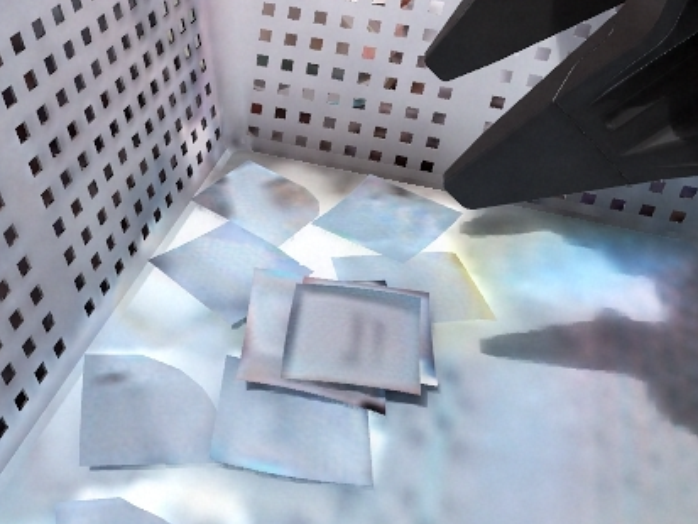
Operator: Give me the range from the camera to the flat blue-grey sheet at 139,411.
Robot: It's 0.238 m away.
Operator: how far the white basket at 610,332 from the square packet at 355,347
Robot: Straight line: 0.105 m.
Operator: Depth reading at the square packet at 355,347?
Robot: It's 0.262 m away.
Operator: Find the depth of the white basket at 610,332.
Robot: 0.304 m or so.
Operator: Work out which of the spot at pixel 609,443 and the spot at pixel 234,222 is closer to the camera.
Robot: It's the spot at pixel 609,443.
